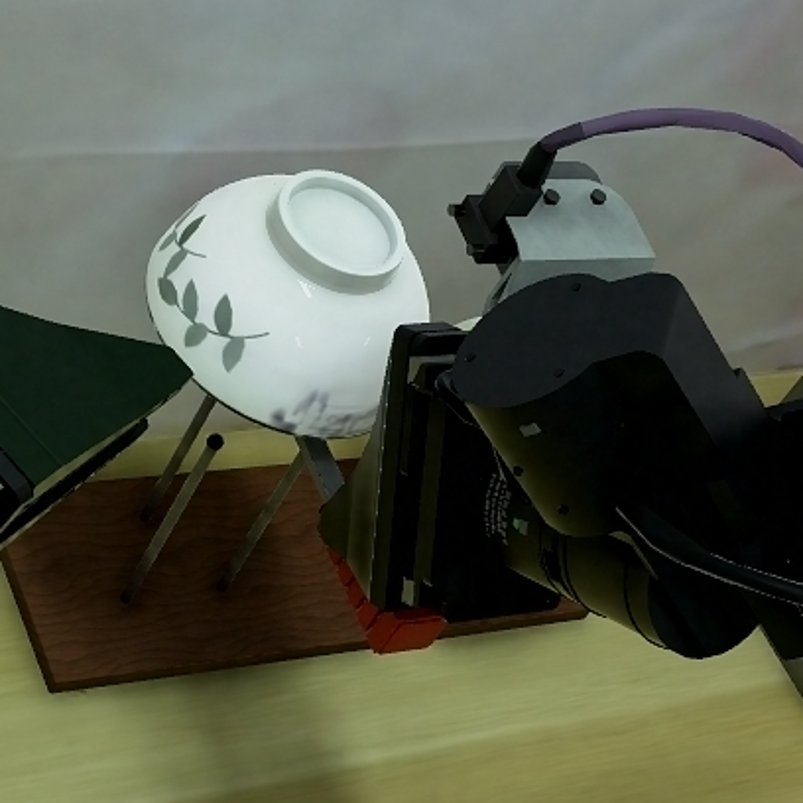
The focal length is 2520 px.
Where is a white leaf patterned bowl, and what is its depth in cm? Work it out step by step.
Position in the image: (290, 349)
Edge pixels: (226, 408), (346, 177)
Apparent size = sqrt((346 - 226)**2 + (408 - 177)**2) = 260 px
Actual size ~ 10.1 cm
Depth = focal length * actual size / apparent size = 2520 * 10.1 / 260 = 97.9 cm
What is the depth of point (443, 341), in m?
0.86
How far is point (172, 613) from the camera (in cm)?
110.7
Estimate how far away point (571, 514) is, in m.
0.77
